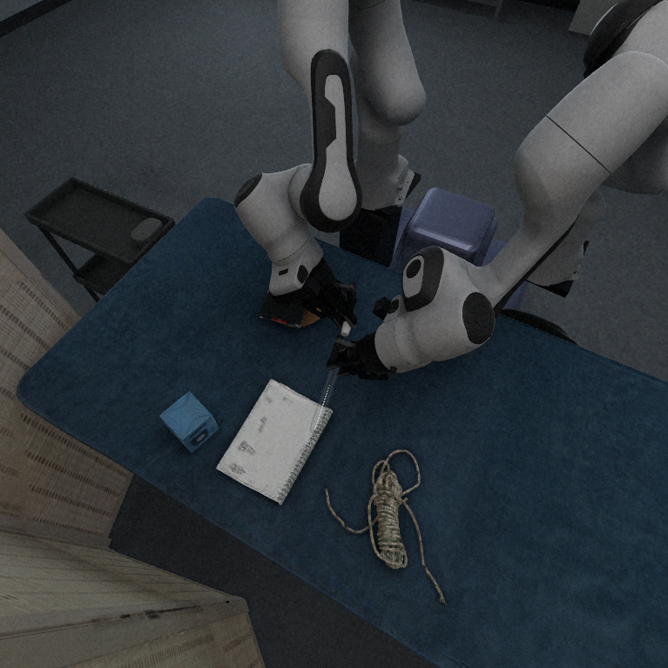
Checking: how far is the blue box at pixel (182, 423) from my camera right now in cm? Format: JSON
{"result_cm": 83.2}
Which has the lower depth value, pixel (318, 333) or pixel (406, 287)? Format: JSON
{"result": "pixel (406, 287)"}
What's the z-distance of pixel (193, 646) from the camera in cm? Format: JSON
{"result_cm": 78.2}
Tell me the distance from the camera to the white spiral notebook at pixel (282, 420). (Unit: cm) Format: JSON
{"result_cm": 91.7}
Pixel (556, 628) is how far from the camera in cm? Format: JSON
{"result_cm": 75.4}
Kindly provide the distance between the blue box at pixel (182, 423) and the white spiral notebook at pixel (282, 420). (Unit: cm) Format: JSON
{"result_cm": 19.8}
If I'm looking through this camera, how far away is pixel (462, 604) in cm? Format: JSON
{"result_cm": 76.9}
How far is pixel (482, 506) from me, looking through this camera in cm? Format: JSON
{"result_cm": 84.8}
